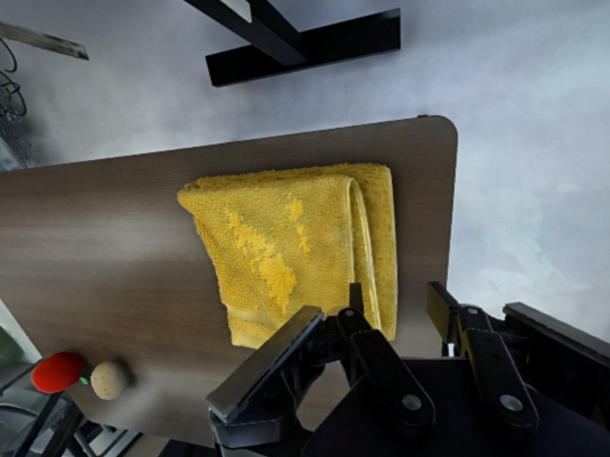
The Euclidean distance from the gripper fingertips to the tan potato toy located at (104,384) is 17 in.
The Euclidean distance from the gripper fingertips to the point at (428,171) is 4 in.
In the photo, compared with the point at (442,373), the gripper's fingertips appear higher.
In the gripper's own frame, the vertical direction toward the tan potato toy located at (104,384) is down.
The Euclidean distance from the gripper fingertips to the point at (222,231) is 6 in.
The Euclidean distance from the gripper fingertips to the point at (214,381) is 12 in.
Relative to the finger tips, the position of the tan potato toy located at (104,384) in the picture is lower.
